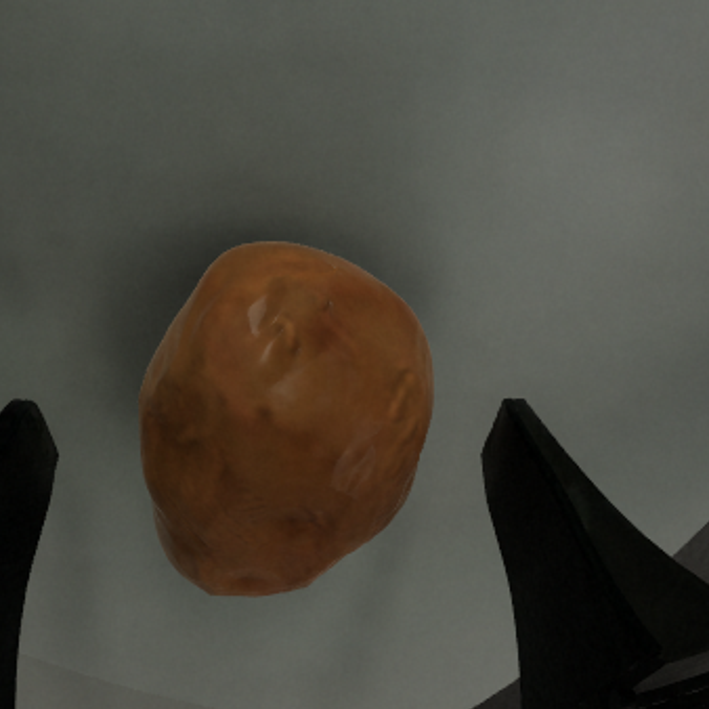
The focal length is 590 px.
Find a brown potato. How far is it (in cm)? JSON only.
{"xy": [294, 443], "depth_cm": 9.8}
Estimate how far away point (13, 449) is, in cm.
10.9
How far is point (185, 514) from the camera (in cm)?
11.2
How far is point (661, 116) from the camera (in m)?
0.125
